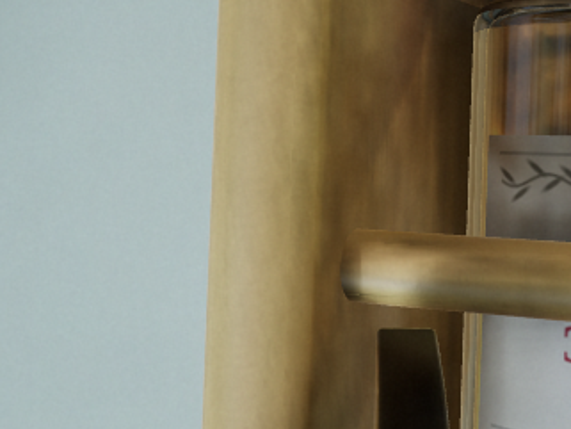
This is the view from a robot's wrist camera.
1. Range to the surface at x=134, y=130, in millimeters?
289 millimeters
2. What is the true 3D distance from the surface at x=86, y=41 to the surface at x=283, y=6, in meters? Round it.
0.14 meters
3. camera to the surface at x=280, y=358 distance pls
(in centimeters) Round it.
16 centimeters
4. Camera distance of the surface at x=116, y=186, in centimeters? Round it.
29 centimeters
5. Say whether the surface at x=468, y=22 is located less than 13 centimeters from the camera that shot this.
nope
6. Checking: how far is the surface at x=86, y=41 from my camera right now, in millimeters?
295 millimeters
